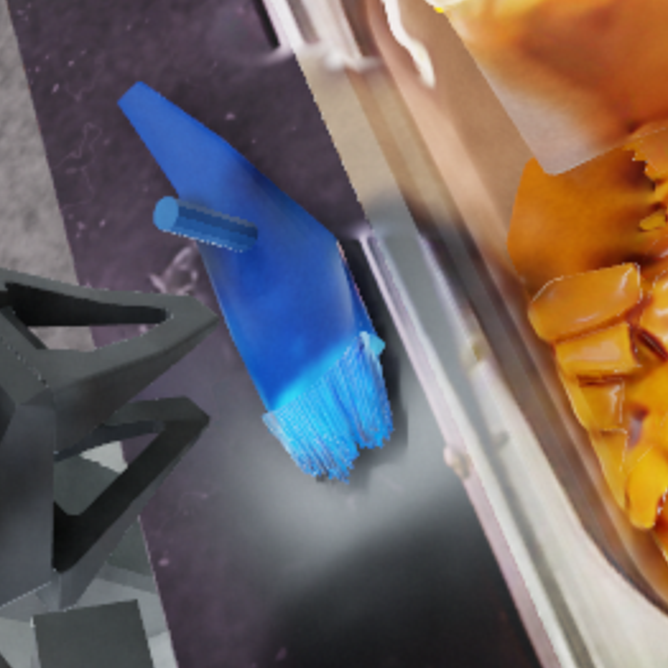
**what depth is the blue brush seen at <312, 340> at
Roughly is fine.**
17 inches

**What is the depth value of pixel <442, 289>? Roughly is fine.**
17 inches

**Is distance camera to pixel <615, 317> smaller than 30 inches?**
yes

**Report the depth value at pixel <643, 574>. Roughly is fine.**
14 inches

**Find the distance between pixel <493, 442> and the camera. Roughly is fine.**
15 inches

